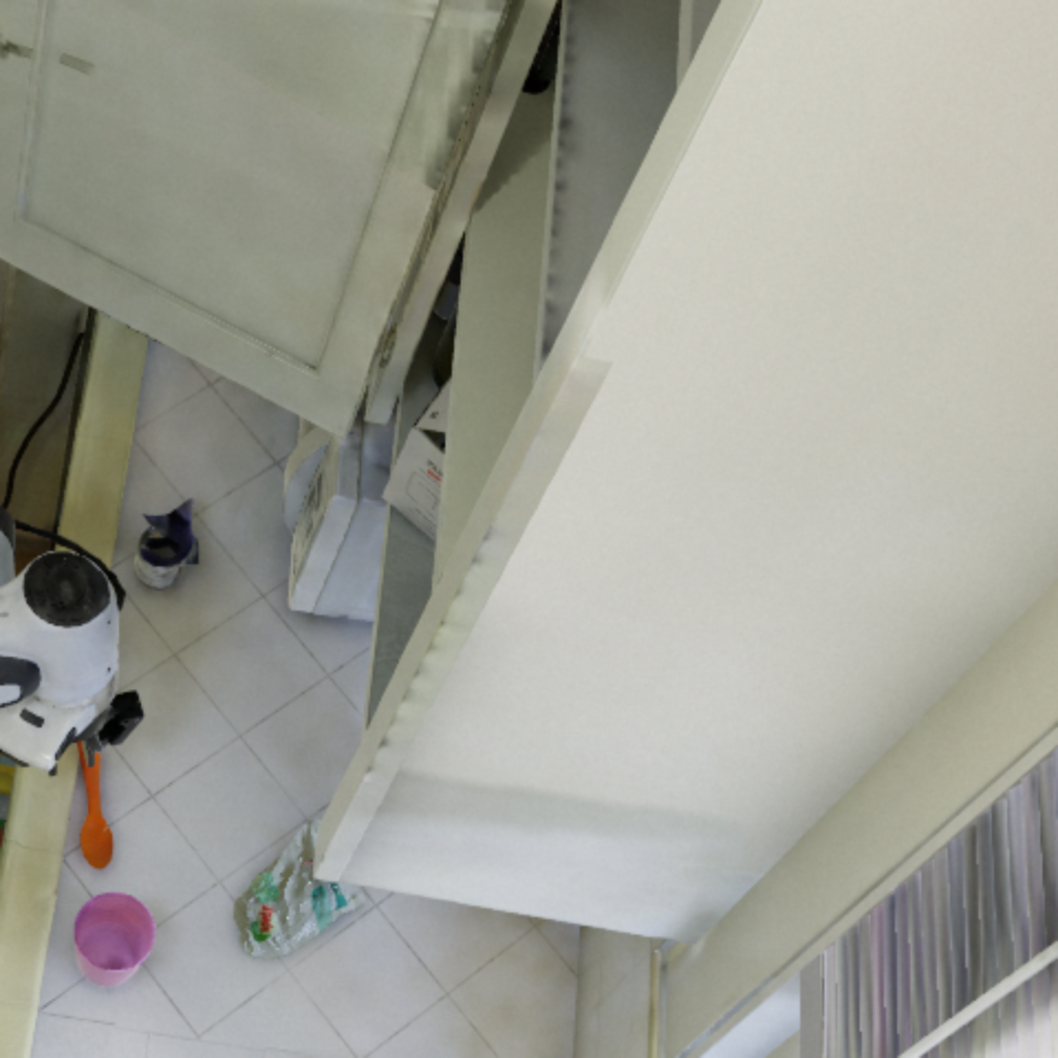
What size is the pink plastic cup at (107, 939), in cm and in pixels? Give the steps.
Actual span: about 8.2 cm
Edge pixels: (79, 968), (143, 904)
Span in pixels = sqrt((143 - 79)^2 + (968 - 904)^2) = 91 px
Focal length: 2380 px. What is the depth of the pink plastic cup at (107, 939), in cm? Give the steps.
Distance = focal length * actual span / span in pixels = 2380 * 8.2 / 91 = 214.5 cm
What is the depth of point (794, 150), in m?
1.081
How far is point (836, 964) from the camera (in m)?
1.627
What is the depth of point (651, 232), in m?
1.146
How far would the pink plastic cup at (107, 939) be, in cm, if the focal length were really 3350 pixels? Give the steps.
Distance = focal length * actual span / span in pixels = 3350 * 8.2 / 91 = 301.9 cm
